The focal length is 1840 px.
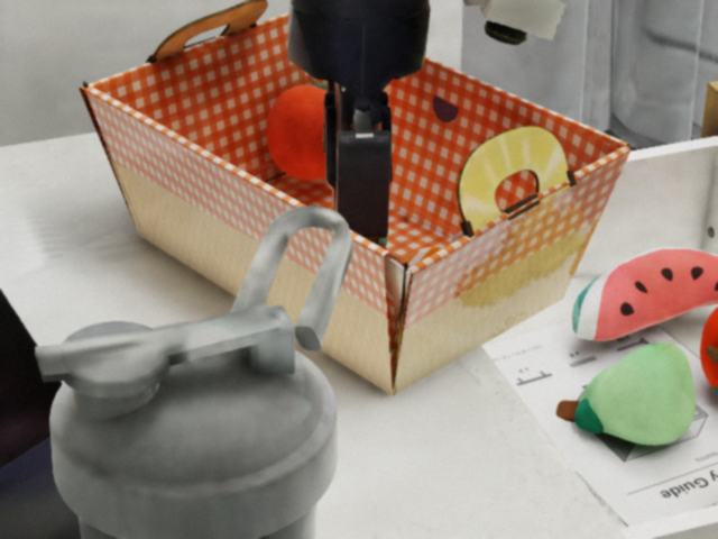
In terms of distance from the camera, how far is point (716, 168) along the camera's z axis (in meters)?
1.366

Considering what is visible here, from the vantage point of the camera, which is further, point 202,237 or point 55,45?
point 55,45

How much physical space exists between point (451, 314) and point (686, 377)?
28.0cm

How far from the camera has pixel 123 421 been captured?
2.005 ft

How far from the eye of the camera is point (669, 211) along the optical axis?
137.6 cm

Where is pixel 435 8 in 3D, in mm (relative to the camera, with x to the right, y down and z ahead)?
(57, -193, 1359)

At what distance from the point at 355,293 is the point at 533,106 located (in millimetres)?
174

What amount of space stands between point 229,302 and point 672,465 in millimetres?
324

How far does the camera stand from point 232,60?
112.5cm

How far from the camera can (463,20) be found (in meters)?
2.881

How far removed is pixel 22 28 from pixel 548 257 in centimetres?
44.0

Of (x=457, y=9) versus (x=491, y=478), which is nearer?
(x=491, y=478)

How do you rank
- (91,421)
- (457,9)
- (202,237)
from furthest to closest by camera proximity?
(457,9) → (202,237) → (91,421)

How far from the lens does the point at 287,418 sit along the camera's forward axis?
0.618m

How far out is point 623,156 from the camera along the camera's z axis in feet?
3.284

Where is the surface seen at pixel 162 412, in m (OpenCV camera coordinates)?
(-0.066, 0.048, 0.612)

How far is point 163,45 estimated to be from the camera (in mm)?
1074
